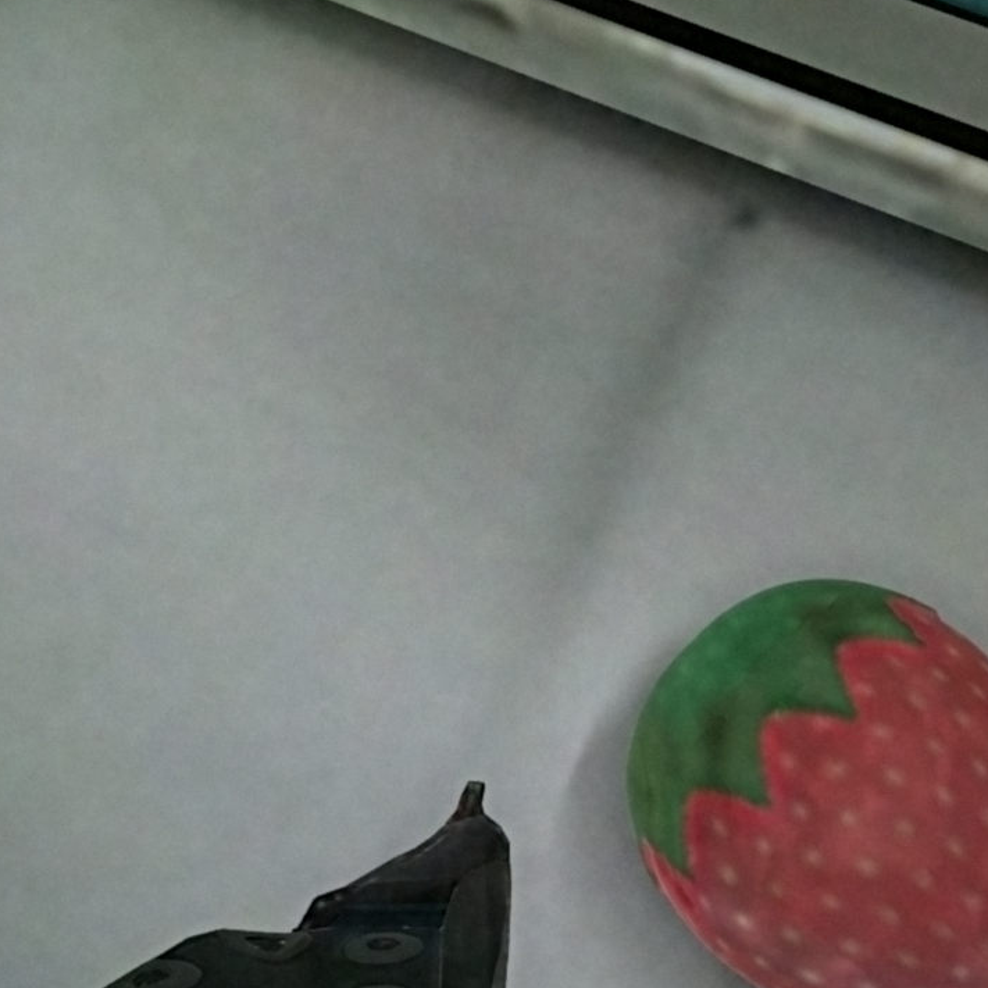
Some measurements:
forward gripper travel left to point column 288, row 350: 0.058m
forward gripper travel left to point column 235, row 545: 0.046m
planar gripper move to point column 235, row 545: left by 0.084m / up by 0.029m
